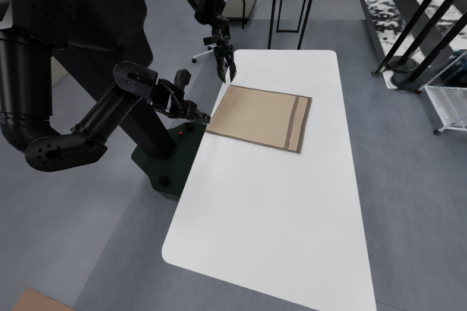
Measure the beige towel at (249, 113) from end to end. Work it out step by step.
Actual span ≈ 40.9 cm
Edges: (217, 107), (305, 125)
Span in the image = √((305 - 217)² + (125 - 107)²) = 90 px
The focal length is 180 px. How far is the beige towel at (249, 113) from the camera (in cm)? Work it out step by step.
Depth = focal length × actual span / span in the image = 180 × 40.9 / 90 = 81.8 cm
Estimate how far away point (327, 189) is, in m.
0.60
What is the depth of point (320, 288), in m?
0.47
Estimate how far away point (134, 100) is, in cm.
50.9
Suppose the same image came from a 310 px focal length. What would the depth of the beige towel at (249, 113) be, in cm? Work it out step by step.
Depth = focal length × actual span / span in the image = 310 × 40.9 / 90 = 140.9 cm
